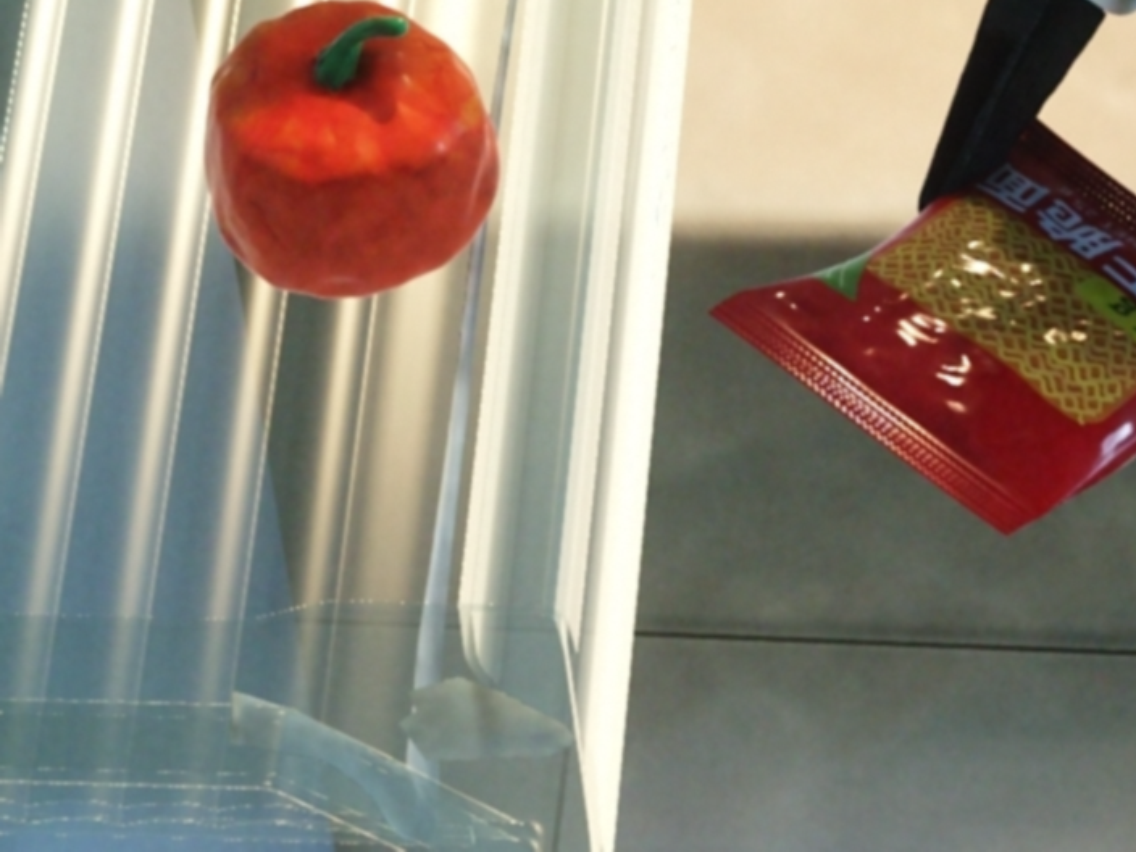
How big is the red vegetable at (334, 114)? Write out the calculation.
Actual size ≈ 7.8 cm
Edges: (298, 6), (392, 288)
Size in the image = √((392 − 298)² + (288 − 6)²) = 297 px
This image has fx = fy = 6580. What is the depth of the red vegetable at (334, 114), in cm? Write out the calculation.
Distance = focal length × actual size ÷ size in the image = 6580 × 7.8 ÷ 297 = 172.8 cm
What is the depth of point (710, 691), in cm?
267.3
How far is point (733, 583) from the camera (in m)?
2.71
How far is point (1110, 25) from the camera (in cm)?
287.4
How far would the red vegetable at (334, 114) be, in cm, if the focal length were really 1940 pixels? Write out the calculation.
Distance = focal length × actual size ÷ size in the image = 1940 × 7.8 ÷ 297 = 50.9 cm
